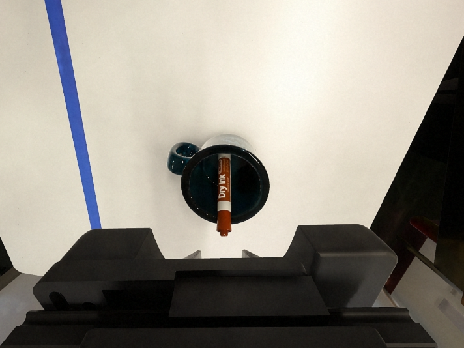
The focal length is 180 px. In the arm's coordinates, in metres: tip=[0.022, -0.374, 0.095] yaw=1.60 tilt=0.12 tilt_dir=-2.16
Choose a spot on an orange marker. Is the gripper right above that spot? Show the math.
Orange marker: at (225, 197)
Going straight down, the gripper lands at: (225, 205)
Gap right in the picture ≈ -0.001 m
Gap up in the picture ≈ 0.007 m
Picture right, in the arm's axes = (cos(yaw), sin(yaw)) = (cos(1.60), sin(1.60)) = (-0.029, 1.000)
Picture up, in the arm's axes = (-sin(yaw), cos(yaw)) = (-1.000, -0.029)
Move = gap right × picture right + gap up × picture up = -0.001 × (-0.029, 1.000) + 0.007 × (-1.000, -0.029) = (-0.007, -0.001) m
Target = tip + move = (0.022, -0.374) + (-0.007, -0.001) = (0.015, -0.375) m
Distance to move = √((-0.007)² + (-0.001)²) = 0.007 m
Lined up (within 0.02 m)? 0.007 < 0.02, so yes
